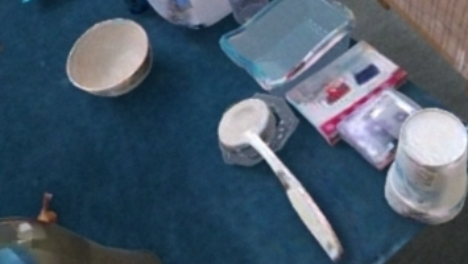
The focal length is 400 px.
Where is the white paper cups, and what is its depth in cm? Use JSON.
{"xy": [440, 196], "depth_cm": 35.5}
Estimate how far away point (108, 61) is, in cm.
59.6
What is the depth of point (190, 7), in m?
0.552
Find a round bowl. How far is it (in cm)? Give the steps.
Position in the image: (99, 65)
Endpoints: (68, 57), (152, 57)
Span in the image = 152 − 68 = 84 px
Real span ≈ 12.0 cm
Distance = focal length × real span / span in the image = 400 × 12.0 / 84 = 57.1 cm
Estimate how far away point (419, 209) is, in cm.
38.4
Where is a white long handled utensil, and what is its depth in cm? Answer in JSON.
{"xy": [255, 141], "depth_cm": 44.9}
